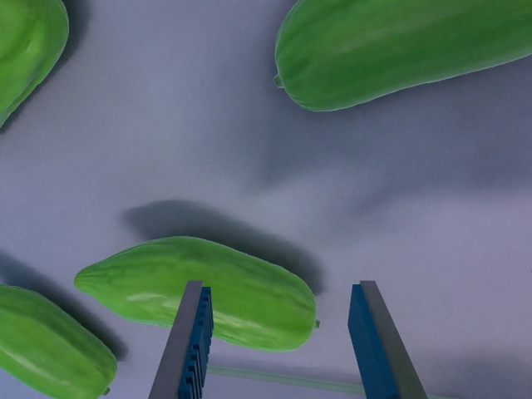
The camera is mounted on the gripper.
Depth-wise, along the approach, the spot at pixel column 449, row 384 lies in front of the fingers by 0.057 m.
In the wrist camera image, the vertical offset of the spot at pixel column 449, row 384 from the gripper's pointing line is 0.120 m down.
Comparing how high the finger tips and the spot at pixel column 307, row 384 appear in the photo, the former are higher.
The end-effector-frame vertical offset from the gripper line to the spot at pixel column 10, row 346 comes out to 0.098 m down.
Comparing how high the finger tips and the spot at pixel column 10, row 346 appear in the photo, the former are higher.
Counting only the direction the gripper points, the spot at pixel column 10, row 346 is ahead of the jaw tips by 0.070 m.
